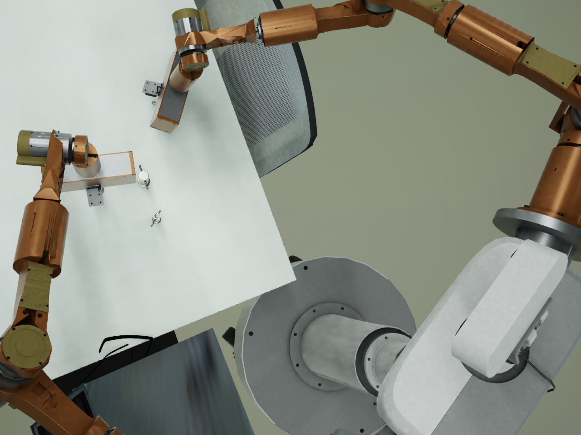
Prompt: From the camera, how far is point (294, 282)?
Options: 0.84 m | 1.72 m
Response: 1.72 m

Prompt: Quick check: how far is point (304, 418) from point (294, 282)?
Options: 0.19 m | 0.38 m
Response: 0.38 m

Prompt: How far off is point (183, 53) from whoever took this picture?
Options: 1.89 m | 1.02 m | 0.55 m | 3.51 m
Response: 1.02 m

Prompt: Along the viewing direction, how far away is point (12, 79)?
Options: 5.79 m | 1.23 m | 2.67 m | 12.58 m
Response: 1.23 m

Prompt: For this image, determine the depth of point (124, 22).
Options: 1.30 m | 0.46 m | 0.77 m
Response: 1.30 m

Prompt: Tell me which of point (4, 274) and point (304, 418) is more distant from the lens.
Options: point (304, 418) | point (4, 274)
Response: point (304, 418)

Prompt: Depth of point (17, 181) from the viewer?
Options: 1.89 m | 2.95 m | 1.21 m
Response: 1.21 m

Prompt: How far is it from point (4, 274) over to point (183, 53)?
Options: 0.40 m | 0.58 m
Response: 0.58 m

